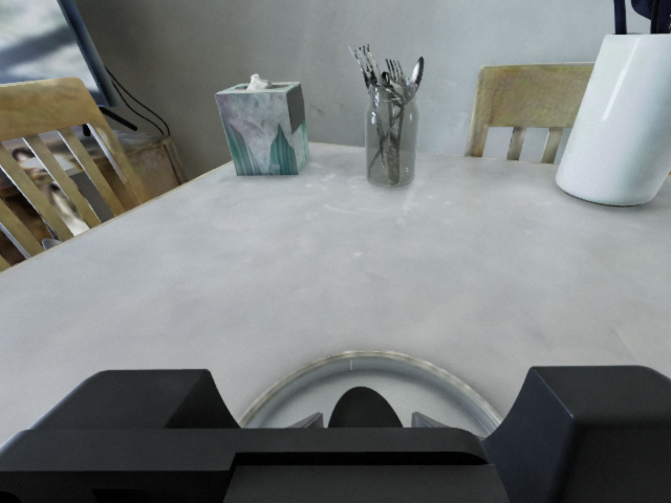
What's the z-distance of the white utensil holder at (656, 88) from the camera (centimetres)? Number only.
29.0
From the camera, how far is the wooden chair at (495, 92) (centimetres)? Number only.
51.8
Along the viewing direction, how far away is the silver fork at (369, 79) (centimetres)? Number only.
41.4
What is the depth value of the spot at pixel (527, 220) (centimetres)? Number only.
35.8
